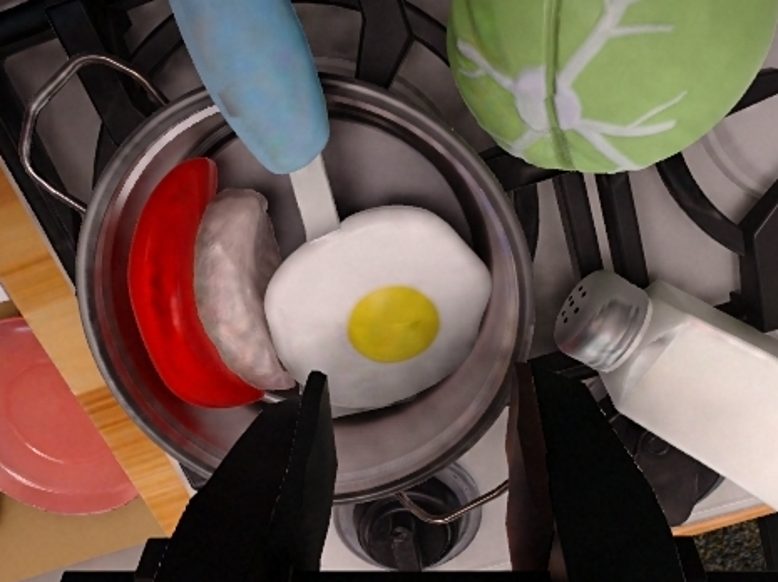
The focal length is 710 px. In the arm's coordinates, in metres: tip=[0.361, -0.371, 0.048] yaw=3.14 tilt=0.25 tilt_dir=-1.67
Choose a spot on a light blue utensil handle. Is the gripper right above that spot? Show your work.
Light blue utensil handle: at (263, 35)
Spot straight below the gripper: (418, 332)
Gap right in the image ≈ -0.024 m
Gap up in the image ≈ 0.063 m
Image right, in the arm's axes = (cos(yaw), sin(yaw)) = (cos(3.14), sin(3.14)) = (-1.000, 0.002)
Image up, in the arm's axes = (-sin(yaw), cos(yaw)) = (-0.002, -1.000)
Move = gap right * image right + gap up * image up = -0.024 * (-1.000, 0.002) + 0.063 * (-0.002, -1.000) = (0.024, -0.063) m
New position = tip + move = (0.361, -0.371) + (0.024, -0.063) = (0.385, -0.434) m
Length of the move = sqrt(0.024^2 + (-0.063)^2) = 0.067 m
Lined up (within 0.02 m)? 0.067 >= 0.02, so no
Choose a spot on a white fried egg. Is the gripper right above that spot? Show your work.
White fried egg: at (347, 298)
Spot straight below the gripper: (418, 332)
Gap right in the image ≈ -0.016 m
Gap up in the image ≈ 0.009 m
Image right, in the arm's axes = (cos(yaw), sin(yaw)) = (cos(3.14), sin(3.14)) = (-1.000, 0.002)
Image up, in the arm's axes = (-sin(yaw), cos(yaw)) = (-0.002, -1.000)
Move = gap right * image right + gap up * image up = -0.016 * (-1.000, 0.002) + 0.009 * (-0.002, -1.000) = (0.016, -0.009) m
New position = tip + move = (0.361, -0.371) + (0.016, -0.009) = (0.377, -0.380) m
Length of the move = sqrt(0.016^2 + (-0.009)^2) = 0.018 m
Lined up (within 0.02 m)? 0.018 < 0.02, so yes
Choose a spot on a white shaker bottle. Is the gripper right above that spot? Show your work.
White shaker bottle: at (770, 444)
Spot straight below the gripper: (418, 332)
Gap right in the image ≈ 0.086 m
Gap up in the image ≈ -0.029 m
Image right, in the arm's axes = (cos(yaw), sin(yaw)) = (cos(3.14), sin(3.14)) = (-1.000, 0.002)
Image up, in the arm's axes = (-sin(yaw), cos(yaw)) = (-0.002, -1.000)
Move = gap right * image right + gap up * image up = 0.086 * (-1.000, 0.002) + (-0.029) * (-0.002, -1.000) = (-0.086, 0.029) m
New position = tip + move = (0.361, -0.371) + (-0.086, 0.029) = (0.275, -0.342) m
Length of the move = sqrt((-0.086)^2 + 0.029^2) = 0.091 m
Lined up (within 0.02 m)? 0.091 >= 0.02, so no
